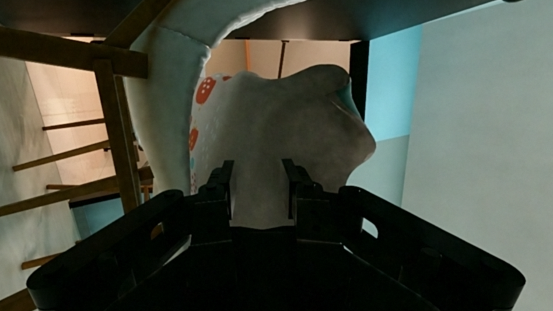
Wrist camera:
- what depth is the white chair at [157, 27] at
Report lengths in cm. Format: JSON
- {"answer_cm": 28.3}
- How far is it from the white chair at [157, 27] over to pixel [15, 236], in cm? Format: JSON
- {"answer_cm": 82.7}
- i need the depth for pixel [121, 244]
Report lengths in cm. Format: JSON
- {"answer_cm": 7.2}
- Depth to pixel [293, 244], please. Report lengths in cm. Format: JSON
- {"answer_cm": 7.6}
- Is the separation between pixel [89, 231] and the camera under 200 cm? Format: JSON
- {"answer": true}
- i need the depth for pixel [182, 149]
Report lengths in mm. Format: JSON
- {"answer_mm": 253}
